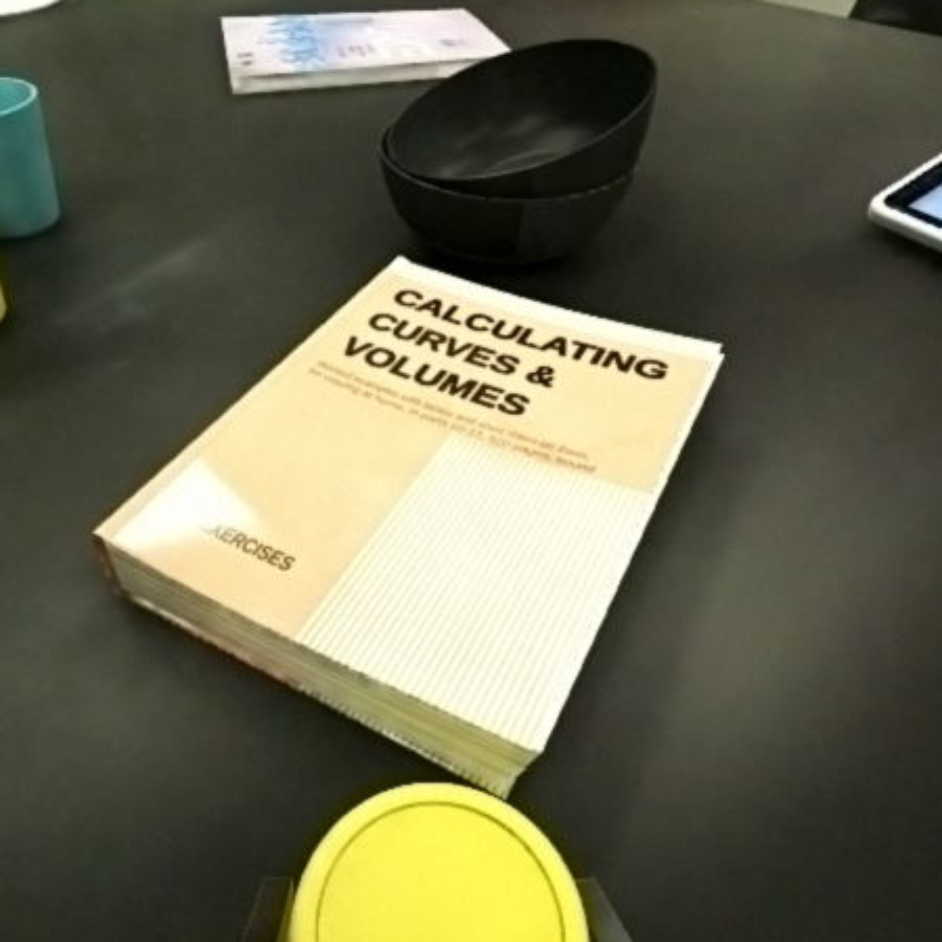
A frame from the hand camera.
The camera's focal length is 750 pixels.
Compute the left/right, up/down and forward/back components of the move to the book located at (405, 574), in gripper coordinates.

3 millimetres to the left, 69 millimetres up, 100 millimetres forward.

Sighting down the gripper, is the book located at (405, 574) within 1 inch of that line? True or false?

False.

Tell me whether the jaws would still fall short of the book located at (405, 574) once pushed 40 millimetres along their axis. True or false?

True.

